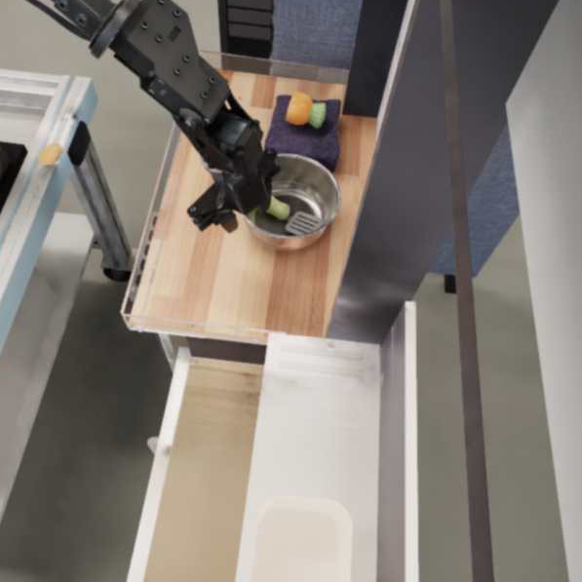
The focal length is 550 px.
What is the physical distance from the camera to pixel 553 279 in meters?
0.201

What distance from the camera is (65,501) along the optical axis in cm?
95.2

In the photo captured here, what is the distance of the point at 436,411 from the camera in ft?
3.513

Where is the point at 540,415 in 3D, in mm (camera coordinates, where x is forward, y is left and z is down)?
(1080, -492, 246)

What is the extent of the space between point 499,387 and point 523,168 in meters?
0.953

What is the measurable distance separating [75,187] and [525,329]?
93.5cm

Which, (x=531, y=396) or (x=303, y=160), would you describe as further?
(x=531, y=396)

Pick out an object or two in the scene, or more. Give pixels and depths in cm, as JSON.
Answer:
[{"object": "orange vegetable", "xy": [296, 112], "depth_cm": 65.3}]

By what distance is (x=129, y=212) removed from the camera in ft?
4.132

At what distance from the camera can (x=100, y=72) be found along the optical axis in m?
1.479

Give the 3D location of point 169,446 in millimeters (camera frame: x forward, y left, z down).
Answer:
(575, 128, 164)

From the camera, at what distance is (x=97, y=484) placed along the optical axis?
3.181 ft

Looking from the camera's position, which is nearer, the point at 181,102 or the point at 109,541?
the point at 181,102

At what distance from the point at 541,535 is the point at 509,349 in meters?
0.356

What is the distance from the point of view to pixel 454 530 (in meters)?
0.967

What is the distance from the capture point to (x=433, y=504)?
0.987 meters

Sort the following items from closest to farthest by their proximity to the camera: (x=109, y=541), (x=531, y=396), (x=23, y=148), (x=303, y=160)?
(x=303, y=160), (x=23, y=148), (x=109, y=541), (x=531, y=396)

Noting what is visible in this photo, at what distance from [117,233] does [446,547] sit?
0.810m
